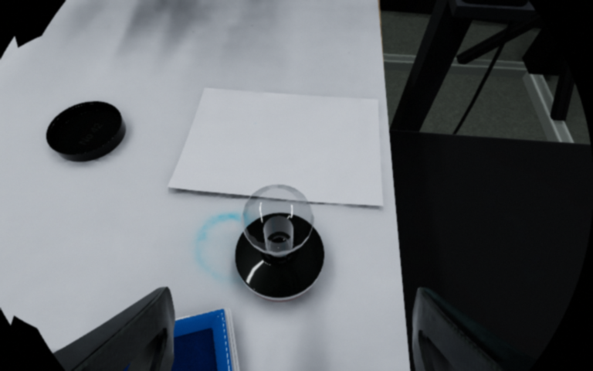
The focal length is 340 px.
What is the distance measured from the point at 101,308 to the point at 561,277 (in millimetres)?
466

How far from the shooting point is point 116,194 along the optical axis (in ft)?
0.770

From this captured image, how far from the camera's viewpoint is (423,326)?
0.095 m

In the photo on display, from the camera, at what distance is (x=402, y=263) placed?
1.307 ft

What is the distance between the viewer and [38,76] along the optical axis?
0.297 metres

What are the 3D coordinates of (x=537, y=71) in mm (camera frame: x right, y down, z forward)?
(956, -452, 1342)

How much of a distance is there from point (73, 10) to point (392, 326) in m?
0.420

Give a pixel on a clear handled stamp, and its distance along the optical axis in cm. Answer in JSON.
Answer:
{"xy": [273, 221], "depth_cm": 14.7}

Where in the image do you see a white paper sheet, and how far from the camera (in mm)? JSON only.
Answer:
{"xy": [303, 141], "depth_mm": 261}

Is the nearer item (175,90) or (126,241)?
(126,241)

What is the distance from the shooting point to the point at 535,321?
36.6 cm

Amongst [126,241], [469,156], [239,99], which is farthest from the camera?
[469,156]

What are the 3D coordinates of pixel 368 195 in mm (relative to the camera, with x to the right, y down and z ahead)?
(50, 7, 234)

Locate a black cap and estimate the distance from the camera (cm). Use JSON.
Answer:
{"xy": [84, 131], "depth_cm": 26.2}

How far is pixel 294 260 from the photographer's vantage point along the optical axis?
0.190 meters

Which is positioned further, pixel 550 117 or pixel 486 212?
pixel 550 117

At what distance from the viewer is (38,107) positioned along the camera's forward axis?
0.911 ft

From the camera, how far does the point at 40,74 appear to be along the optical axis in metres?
0.299

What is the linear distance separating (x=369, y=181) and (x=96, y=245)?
0.186 metres

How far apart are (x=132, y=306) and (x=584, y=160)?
609 millimetres
